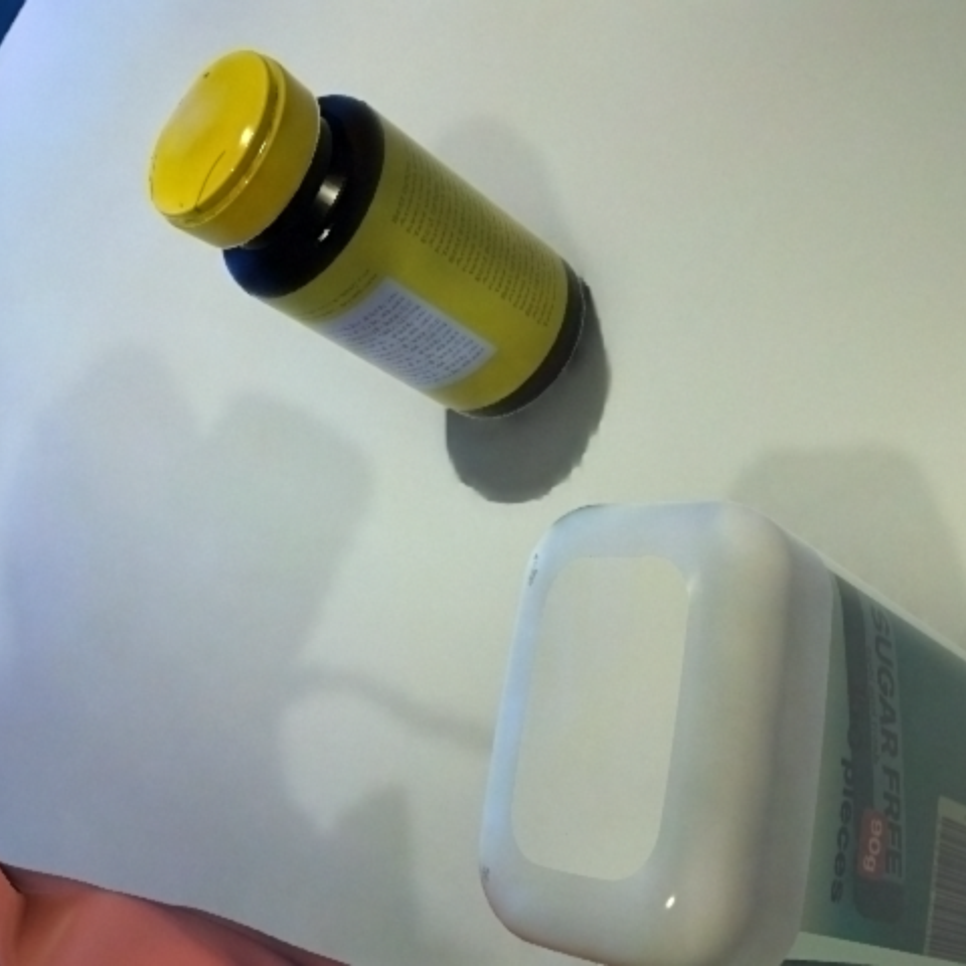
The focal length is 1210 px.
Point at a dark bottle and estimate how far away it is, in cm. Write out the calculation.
Location: (351, 254)
Opposite edges: (362, 359), (470, 184)
Apparent size = √((470 - 362)² + (359 - 184)²) = 206 px
Physical size ≈ 4.8 cm
Depth = focal length × physical size / apparent size = 1210 × 4.8 / 206 = 28.2 cm
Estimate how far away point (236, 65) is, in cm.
25.2
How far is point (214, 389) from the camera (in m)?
0.421
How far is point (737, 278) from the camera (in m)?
0.281
